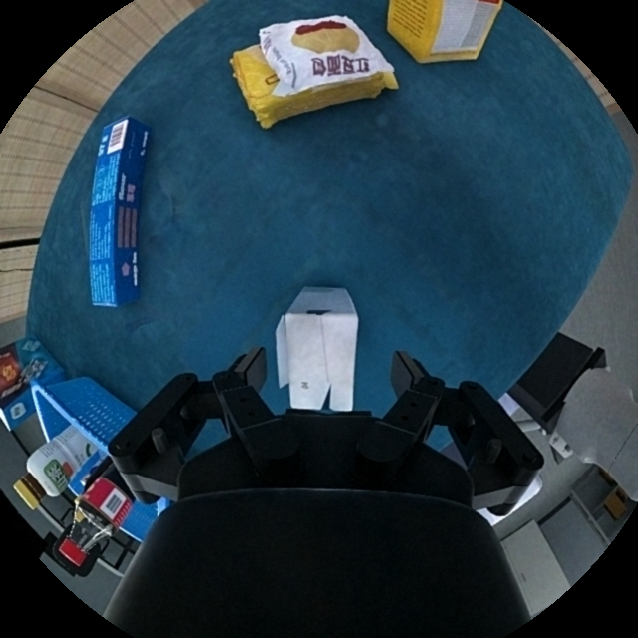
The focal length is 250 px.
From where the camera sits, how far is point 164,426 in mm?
73

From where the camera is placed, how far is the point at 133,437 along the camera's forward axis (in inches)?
2.35

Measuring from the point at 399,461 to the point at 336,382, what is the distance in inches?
3.71

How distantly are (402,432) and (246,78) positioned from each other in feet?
0.878

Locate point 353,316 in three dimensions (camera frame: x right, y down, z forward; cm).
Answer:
(1.9, -0.1, 13.8)

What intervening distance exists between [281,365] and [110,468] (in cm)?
32.7

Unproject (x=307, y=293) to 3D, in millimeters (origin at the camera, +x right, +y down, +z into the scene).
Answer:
(-9, -20, 203)

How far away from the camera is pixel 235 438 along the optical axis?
0.070 metres

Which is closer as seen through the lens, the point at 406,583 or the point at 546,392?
the point at 406,583

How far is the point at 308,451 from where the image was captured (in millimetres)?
66

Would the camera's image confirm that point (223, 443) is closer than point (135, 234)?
Yes

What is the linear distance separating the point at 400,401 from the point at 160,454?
83 mm

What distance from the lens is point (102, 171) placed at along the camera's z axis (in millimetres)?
171

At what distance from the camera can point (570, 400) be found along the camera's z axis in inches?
9.73

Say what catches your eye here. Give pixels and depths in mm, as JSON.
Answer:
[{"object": "white snack packet", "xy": [318, 54], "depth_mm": 115}, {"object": "white drink bottle", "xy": [73, 456], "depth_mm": 193}, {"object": "long blue box", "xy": [112, 186], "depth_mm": 177}, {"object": "cola bottle", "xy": [111, 497], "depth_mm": 180}, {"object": "white carton", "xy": [322, 326], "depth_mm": 140}]

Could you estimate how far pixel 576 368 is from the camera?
26.3cm

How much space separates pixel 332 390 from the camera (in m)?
0.150
